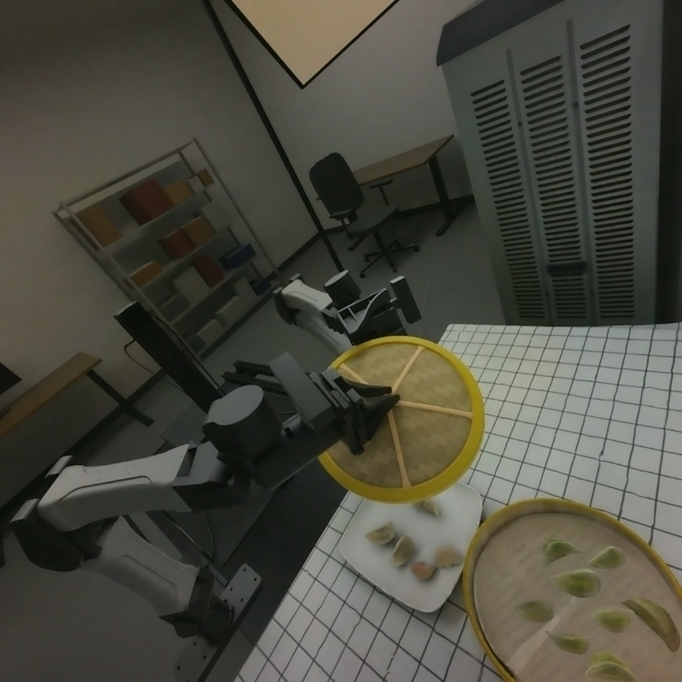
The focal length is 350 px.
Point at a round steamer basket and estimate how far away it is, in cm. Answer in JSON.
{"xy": [530, 504], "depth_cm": 57.3}
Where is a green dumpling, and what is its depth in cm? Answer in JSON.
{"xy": [658, 622], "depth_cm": 42.3}
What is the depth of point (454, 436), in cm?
47.5
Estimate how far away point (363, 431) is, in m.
0.440
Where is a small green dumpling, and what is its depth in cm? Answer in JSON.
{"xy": [610, 556], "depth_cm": 48.9}
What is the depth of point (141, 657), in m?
1.540
